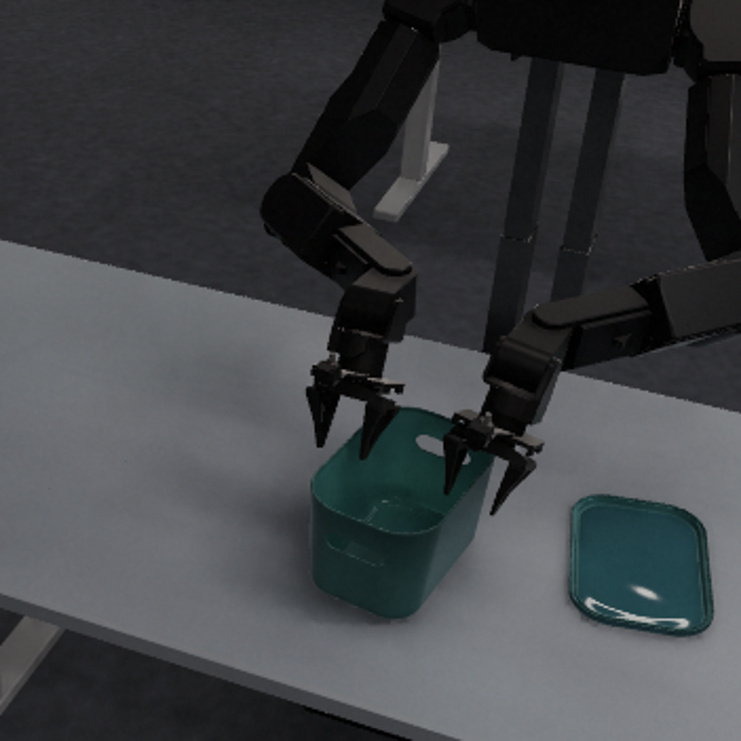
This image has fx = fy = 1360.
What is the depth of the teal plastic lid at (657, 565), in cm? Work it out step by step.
True size ≈ 17.8 cm
Endpoints: (570, 563), (708, 567)
Apparent size = √((708 − 570)² + (567 − 563)²) = 138 px
Distance = focal length × true size / apparent size = 1360 × 17.8 / 138 = 175.4 cm
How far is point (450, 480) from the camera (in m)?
1.619
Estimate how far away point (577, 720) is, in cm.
151.8
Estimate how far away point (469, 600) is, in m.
1.674
